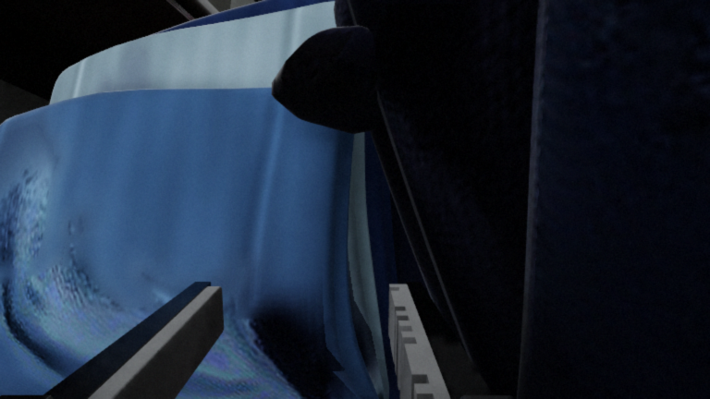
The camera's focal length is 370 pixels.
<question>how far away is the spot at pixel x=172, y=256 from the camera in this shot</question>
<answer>Depth: 13.7 centimeters.</answer>
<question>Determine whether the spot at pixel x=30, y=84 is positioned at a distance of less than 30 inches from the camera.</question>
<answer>no</answer>
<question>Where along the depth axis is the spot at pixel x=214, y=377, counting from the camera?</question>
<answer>About 13.5 centimeters from the camera.</answer>
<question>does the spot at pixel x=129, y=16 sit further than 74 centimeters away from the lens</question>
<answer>yes</answer>
